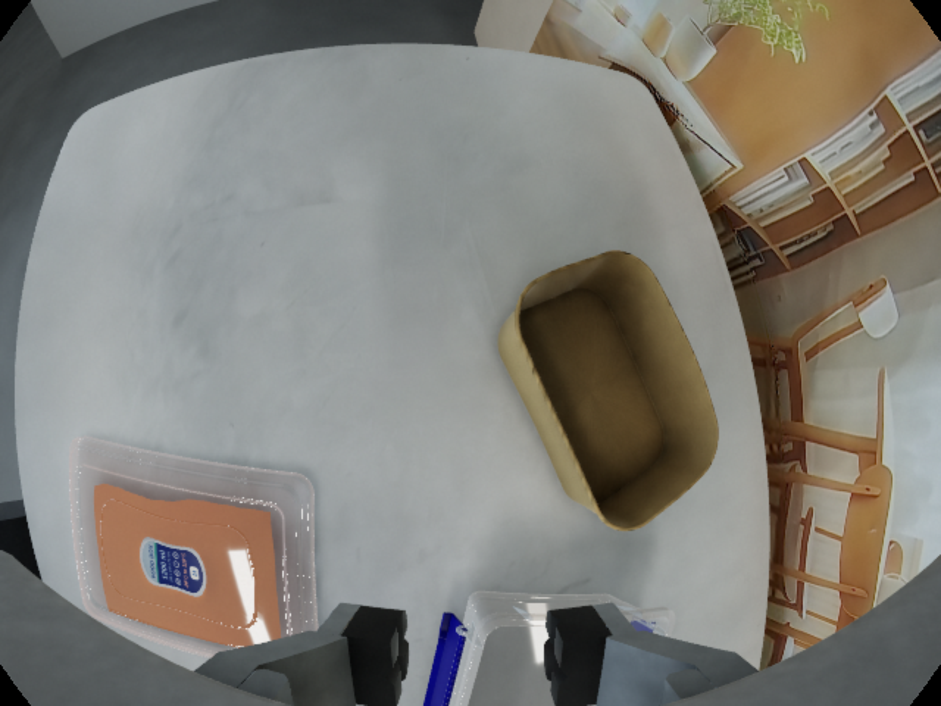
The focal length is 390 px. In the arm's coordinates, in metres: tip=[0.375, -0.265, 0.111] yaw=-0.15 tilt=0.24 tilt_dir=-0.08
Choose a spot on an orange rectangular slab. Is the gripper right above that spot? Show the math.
Orange rectangular slab: at (149, 511)
Where the gripper would land: (414, 502)
Error right in the image ≈ -0.181 m
Error up in the image ≈ -0.019 m
Image right, in the arm's axes = (cos(yaw), sin(yaw)) = (cos(-0.15), sin(-0.15)) = (0.989, -0.149)
Image up, in the arm's axes = (-sin(yaw), cos(yaw)) = (0.149, 0.989)
Move = error right * image right + error up * image up = -0.181 * (0.989, -0.149) + (-0.019) * (0.149, 0.989) = (-0.182, 0.008) m
Target = tip + move = (0.375, -0.265) + (-0.182, 0.008) = (0.193, -0.257) m
Length of the move = sqrt((-0.182)^2 + 0.008^2) = 0.182 m
Lined up (within 0.02 m)? 0.182 >= 0.02, so no
